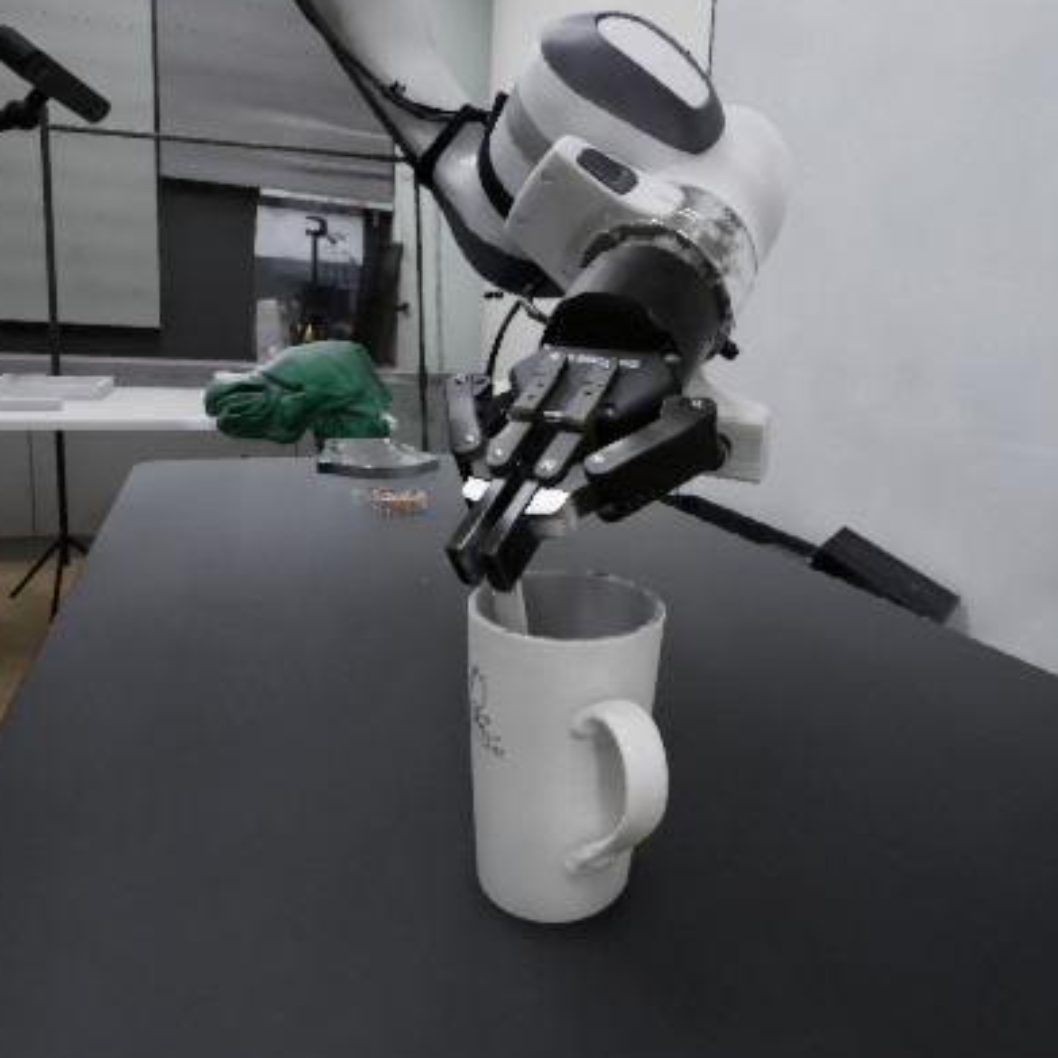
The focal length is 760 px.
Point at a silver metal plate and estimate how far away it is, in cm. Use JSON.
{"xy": [336, 458], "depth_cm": 119.5}
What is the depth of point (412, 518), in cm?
93.9
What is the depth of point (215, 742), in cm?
42.9
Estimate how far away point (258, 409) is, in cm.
183.4
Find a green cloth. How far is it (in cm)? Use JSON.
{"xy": [355, 399], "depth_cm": 197.2}
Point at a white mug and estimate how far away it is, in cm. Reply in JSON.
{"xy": [545, 851], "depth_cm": 30.5}
